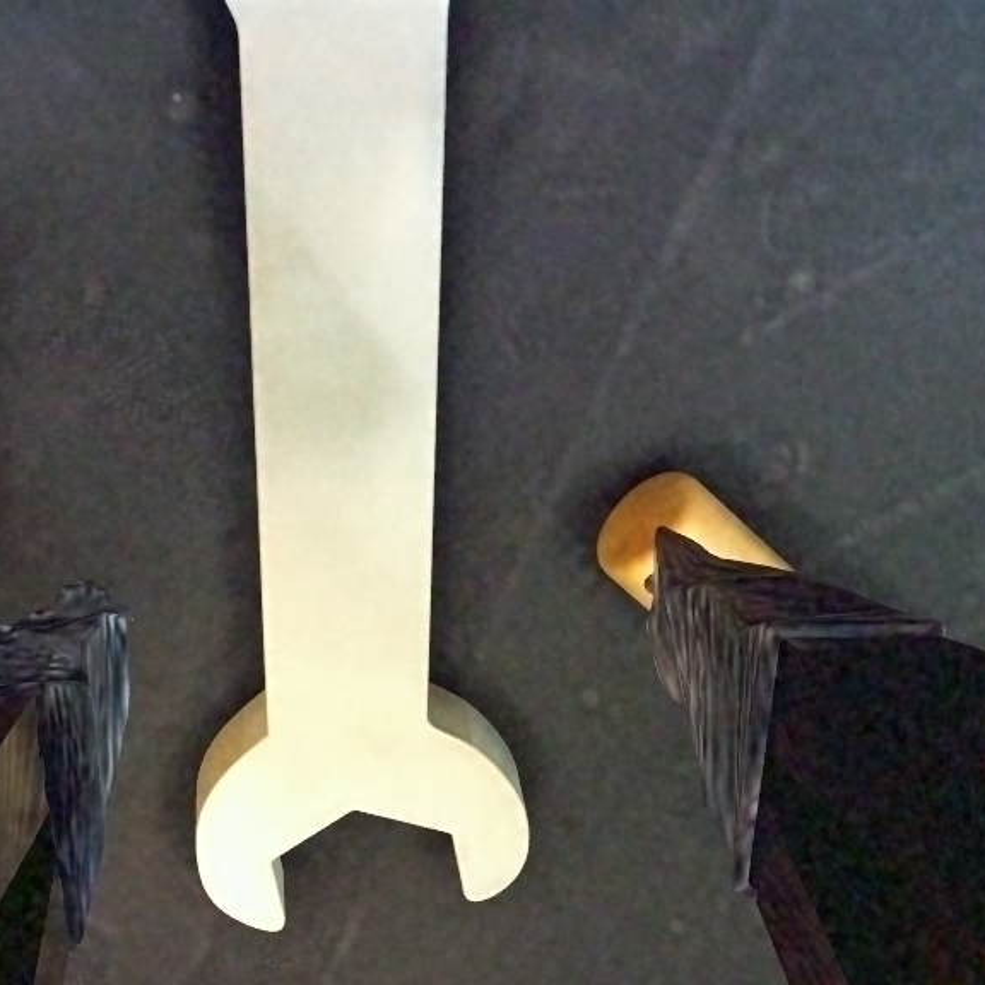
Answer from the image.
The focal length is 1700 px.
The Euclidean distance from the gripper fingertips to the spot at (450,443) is 54 millimeters.
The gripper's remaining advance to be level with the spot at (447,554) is 50 millimeters.
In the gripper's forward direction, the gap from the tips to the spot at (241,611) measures 50 millimeters.
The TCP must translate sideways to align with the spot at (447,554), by 13 millimeters to the right.
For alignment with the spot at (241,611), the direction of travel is left.
